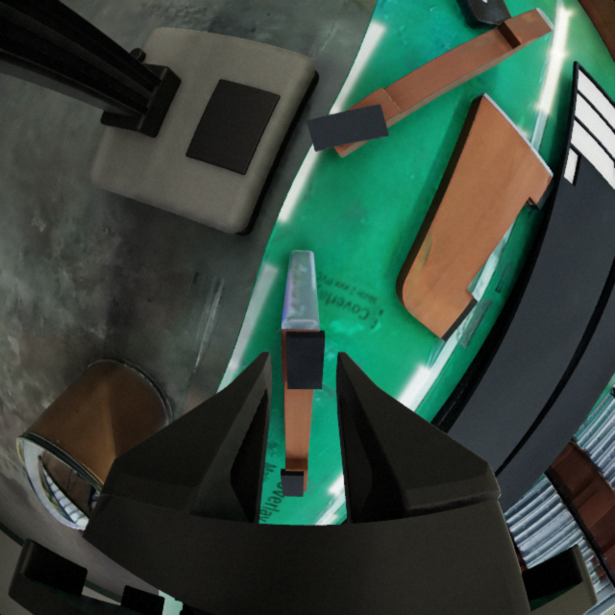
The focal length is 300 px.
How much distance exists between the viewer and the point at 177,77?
483 millimetres

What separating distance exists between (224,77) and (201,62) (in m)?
0.08

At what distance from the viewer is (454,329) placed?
0.19 metres

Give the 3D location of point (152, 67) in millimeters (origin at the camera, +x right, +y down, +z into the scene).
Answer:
(-328, -507, 427)

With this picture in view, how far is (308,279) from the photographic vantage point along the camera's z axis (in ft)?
0.48

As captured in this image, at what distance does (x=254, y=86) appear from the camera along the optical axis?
1.729 feet

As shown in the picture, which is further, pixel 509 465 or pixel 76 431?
pixel 76 431

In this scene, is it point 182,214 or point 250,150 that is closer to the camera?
point 250,150

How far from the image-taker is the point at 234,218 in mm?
625

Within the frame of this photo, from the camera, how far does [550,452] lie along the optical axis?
23.6 cm

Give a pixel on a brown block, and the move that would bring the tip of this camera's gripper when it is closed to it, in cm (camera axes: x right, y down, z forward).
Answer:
[478, 58], offset (8.8, -14.9, -2.0)

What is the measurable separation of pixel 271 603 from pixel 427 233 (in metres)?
0.18

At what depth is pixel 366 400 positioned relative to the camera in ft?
0.23

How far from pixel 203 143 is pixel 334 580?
0.70 m

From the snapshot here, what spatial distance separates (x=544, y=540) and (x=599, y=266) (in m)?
0.32

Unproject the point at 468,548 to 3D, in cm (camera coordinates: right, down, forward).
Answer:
(2.4, 3.5, 2.9)

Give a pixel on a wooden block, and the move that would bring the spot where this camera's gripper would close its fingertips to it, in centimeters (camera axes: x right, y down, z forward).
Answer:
(451,233), offset (9.0, -6.8, 5.0)

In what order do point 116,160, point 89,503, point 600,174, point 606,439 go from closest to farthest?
point 600,174
point 606,439
point 116,160
point 89,503

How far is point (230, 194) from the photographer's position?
605 millimetres
